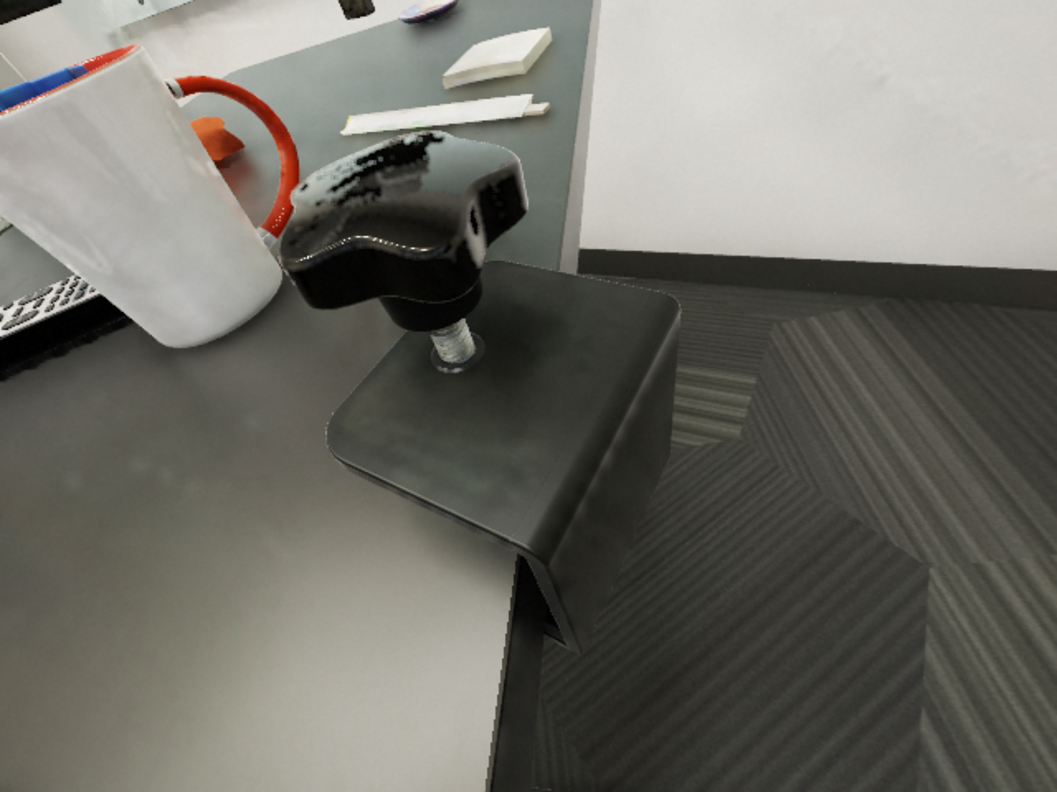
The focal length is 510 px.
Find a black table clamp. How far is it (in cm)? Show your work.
Location: (547, 365)
Edge pixels: (290, 195), (652, 497)
Apparent size = sqrt((652 - 290)**2 + (497 - 195)**2) = 471 px
Actual size ~ 12.6 cm
Distance = focal length * actual size / apparent size = 510 * 12.6 / 471 = 13.6 cm
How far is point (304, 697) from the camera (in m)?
0.128
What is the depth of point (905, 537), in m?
0.868
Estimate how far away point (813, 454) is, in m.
1.009
